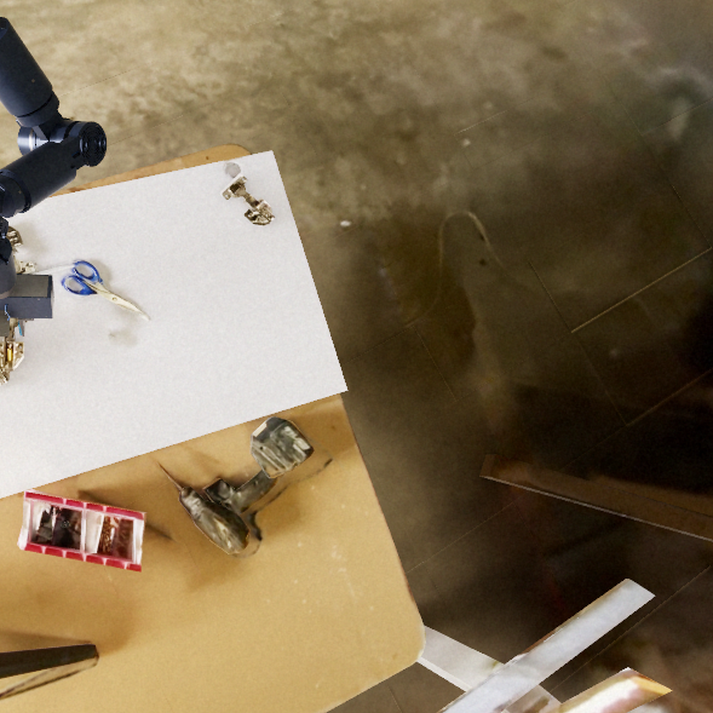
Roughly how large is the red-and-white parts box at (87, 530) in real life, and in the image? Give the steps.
Real size ≈ 19.9 cm
Endpoints: (23, 519), (142, 541)
Apparent size = √((142 − 23)² + (541 − 519)²) = 121 px
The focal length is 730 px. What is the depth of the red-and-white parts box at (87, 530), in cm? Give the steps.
Depth = focal length × real size / apparent size = 730 × 19.9 / 121 = 120.1 cm
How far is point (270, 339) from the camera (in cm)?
140.9
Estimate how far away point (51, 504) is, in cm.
124.1
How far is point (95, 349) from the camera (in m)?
1.339
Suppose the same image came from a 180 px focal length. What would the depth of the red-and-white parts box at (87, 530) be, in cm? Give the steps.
Depth = focal length × real size / apparent size = 180 × 19.9 / 121 = 29.6 cm
